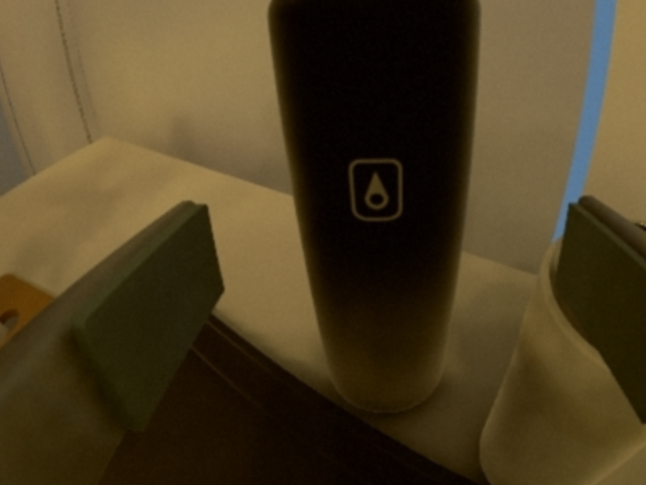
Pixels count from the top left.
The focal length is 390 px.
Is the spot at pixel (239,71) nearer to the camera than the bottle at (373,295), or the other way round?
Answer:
the bottle at (373,295)
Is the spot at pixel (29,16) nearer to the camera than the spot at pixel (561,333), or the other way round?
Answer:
the spot at pixel (561,333)
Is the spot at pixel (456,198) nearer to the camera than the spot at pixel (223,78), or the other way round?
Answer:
the spot at pixel (456,198)
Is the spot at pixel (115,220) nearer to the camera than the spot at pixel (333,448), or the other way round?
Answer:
the spot at pixel (333,448)
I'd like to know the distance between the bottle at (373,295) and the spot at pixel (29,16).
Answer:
152.7 cm
